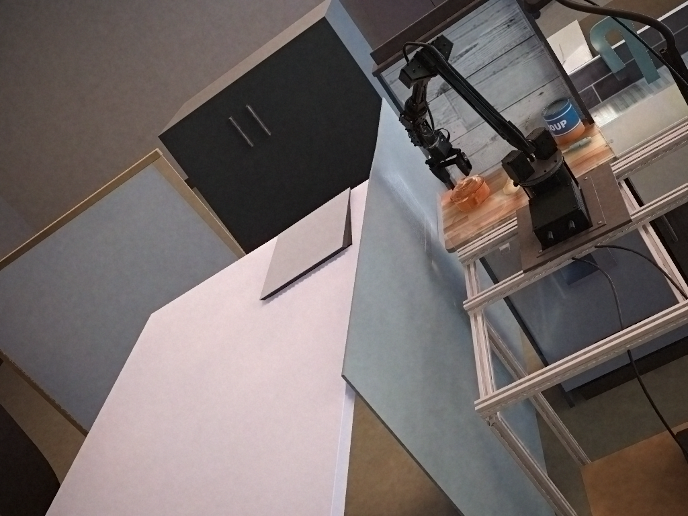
* **distance from camera to the laptop at (318, 244):** 1.65 metres.
* **the orange pot at (476, 197) compared to the spot at pixel (524, 339), nearer:** The orange pot at (476, 197).
* **the soup can at (571, 127) z-depth:** 1.70 metres.
* **depth reading for the spot at pixel (607, 222):** 1.26 metres.
* **measured depth of the spot at pixel (92, 200):** 2.42 metres.
* **the spot at pixel (445, 74) or the spot at pixel (585, 139) farther away:** The spot at pixel (585, 139).
* **depth reading for the spot at pixel (658, 201):** 1.24 metres.
* **the spot at pixel (363, 455) depth value:** 2.24 metres.
